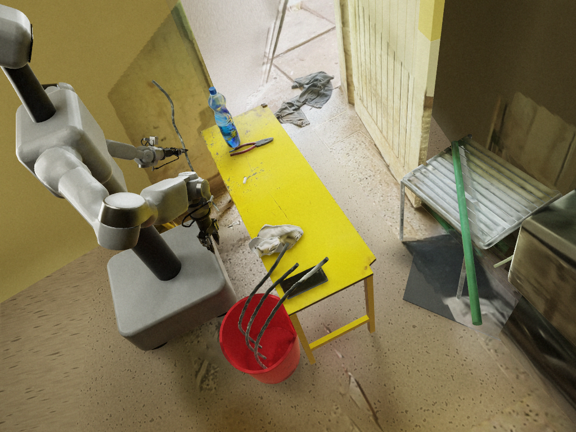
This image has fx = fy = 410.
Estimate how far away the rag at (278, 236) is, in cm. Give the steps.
True size ≈ 21.2 cm
Opposite edges: (248, 245), (302, 230)
Size in pixels = √((302 − 248)² + (245 − 230)²) = 56 px
Depth = focal length × true size ÷ size in pixels = 410 × 21.2 ÷ 56 = 155.2 cm
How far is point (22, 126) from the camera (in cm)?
119.6
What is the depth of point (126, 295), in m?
1.890
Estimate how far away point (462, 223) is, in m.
1.511
